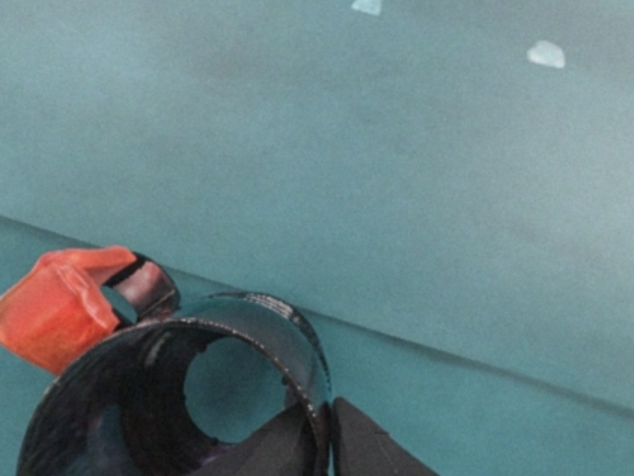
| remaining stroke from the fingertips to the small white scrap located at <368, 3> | 6.0 centimeters |
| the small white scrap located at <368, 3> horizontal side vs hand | Right |
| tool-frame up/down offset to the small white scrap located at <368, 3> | Up 17.3 centimeters |
